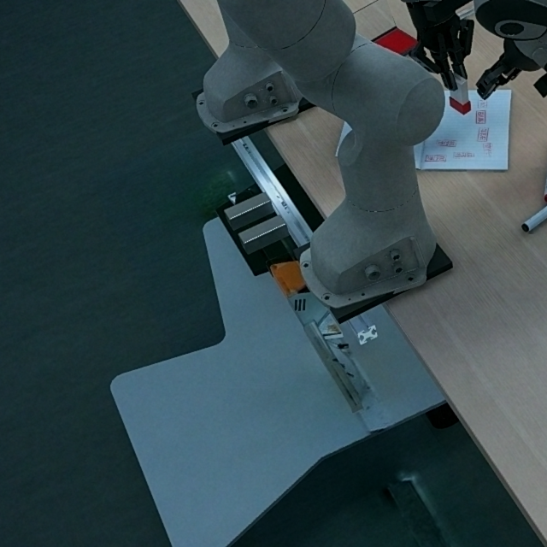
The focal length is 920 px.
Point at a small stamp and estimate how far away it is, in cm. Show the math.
Location: (459, 102)
Edges: (456, 73), (461, 113)
Size in pixels = sqrt((461 - 456)^2 + (113 - 73)^2) = 40 px
Real size ≈ 7.2 cm
Depth = focal length * real size / size in pixels = 920 * 7.2 / 40 = 165.6 cm
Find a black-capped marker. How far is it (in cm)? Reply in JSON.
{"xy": [529, 226], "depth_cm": 148.3}
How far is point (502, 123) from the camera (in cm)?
166.5
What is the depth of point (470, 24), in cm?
155.7
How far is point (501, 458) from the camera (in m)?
1.236
